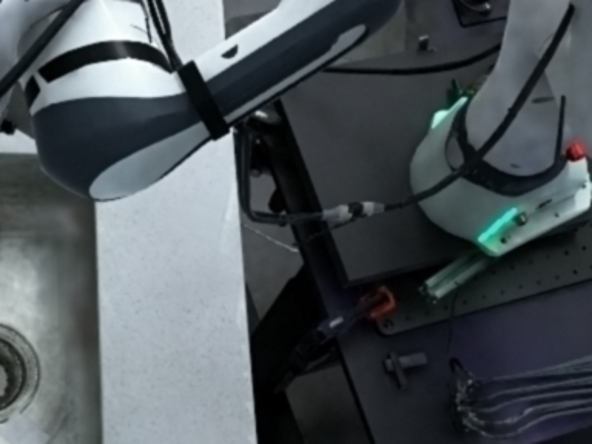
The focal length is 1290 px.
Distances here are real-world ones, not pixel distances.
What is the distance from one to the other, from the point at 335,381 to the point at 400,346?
78.4cm

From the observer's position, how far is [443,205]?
1.473 m

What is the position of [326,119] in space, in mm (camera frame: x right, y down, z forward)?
(35, -119, 1513)

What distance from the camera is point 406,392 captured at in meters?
1.465

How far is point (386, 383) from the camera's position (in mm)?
1463

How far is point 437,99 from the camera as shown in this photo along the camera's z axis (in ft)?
5.129

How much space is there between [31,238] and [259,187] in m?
0.954

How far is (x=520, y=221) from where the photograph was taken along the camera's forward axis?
1.477 m

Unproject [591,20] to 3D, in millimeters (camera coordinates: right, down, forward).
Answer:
(250, -171, 1115)

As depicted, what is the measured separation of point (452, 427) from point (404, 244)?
0.213m

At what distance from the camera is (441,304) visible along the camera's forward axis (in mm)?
1506

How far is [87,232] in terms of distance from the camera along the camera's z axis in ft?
4.750

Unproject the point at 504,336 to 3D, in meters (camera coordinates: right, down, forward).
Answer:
(0.243, 0.134, 1.524)

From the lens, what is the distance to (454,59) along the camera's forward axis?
1593mm

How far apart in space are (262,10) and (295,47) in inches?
68.48

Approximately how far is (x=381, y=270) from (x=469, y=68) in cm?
30.2

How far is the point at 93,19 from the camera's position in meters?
0.826

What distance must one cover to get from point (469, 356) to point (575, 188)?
9.03 inches
